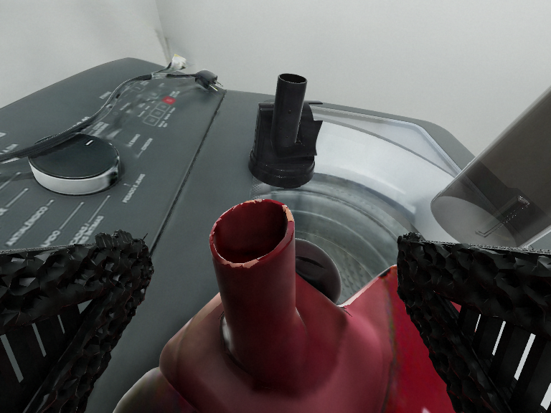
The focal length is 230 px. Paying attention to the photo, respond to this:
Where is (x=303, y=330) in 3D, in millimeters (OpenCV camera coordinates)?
(12, 56, 105)

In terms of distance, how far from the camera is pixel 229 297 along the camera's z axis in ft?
0.22

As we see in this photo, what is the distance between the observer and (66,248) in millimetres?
49

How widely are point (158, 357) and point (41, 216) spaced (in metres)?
0.15

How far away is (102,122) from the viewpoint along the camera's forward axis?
0.27 m

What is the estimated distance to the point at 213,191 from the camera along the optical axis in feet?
0.84

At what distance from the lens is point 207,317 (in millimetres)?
114

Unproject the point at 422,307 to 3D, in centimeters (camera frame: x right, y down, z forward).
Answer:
(4.1, 2.8, 6.4)

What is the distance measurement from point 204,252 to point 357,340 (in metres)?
0.14

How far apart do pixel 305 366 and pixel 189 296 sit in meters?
0.10

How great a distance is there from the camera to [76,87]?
298 mm

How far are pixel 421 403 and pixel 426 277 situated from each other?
9.9 cm

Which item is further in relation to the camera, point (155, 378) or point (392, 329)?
point (392, 329)

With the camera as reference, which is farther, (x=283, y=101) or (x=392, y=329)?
(x=283, y=101)

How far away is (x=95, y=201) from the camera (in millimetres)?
210

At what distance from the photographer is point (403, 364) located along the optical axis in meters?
0.12
